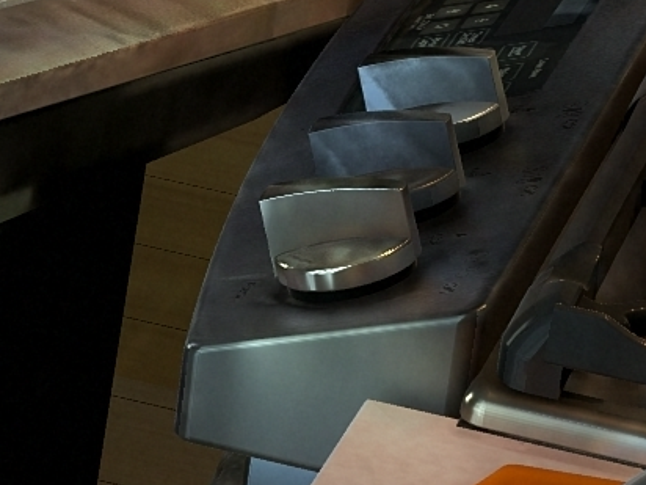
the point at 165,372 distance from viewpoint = 3.66 m
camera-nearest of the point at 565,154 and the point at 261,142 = The point at 565,154
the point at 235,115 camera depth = 2.36 m
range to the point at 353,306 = 1.59 m
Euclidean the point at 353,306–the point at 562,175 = 0.12 m
